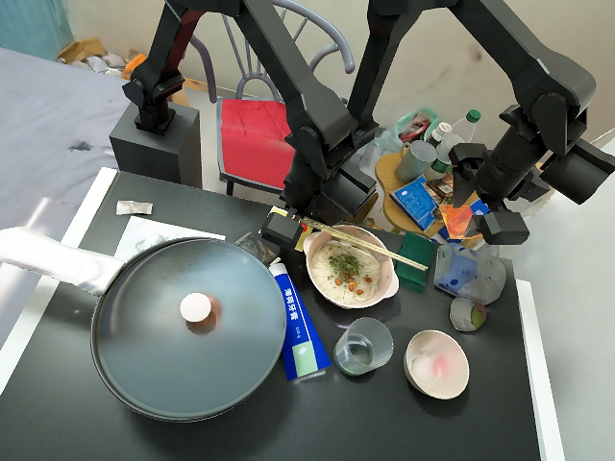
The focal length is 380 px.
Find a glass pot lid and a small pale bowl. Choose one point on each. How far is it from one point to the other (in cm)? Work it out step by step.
Glass pot lid: at (186, 313), depth ≈ 46.6 cm
Small pale bowl: at (436, 373), depth ≈ 65.4 cm
Difference across the image ≈ 39.3 cm
Depth difference = 65.4 - 46.6 = 18.8 cm
Distance = √(difference across the image² + depth difference²) = √(39.3² + 18.8²) = 43.6 cm
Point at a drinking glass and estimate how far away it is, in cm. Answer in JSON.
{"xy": [372, 335], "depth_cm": 61.9}
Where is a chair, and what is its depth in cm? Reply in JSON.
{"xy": [212, 89], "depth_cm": 128.2}
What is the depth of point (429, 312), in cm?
71.5
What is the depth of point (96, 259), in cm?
51.7
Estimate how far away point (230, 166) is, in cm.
118.3
